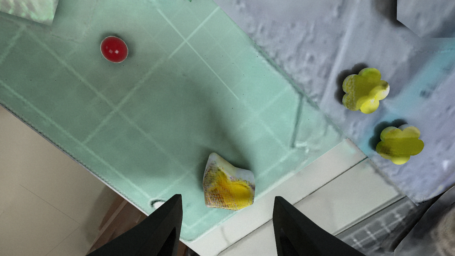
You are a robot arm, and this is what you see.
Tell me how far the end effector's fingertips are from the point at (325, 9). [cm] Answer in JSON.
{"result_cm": 9.8}

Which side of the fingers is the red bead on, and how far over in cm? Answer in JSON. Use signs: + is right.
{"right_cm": -4.8}

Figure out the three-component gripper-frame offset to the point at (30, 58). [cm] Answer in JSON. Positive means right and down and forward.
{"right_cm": -9.0, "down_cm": -6.7, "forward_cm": 2.0}

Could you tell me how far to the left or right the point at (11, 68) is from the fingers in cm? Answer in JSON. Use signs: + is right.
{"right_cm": -10.1}

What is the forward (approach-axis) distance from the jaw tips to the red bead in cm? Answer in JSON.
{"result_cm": 1.0}

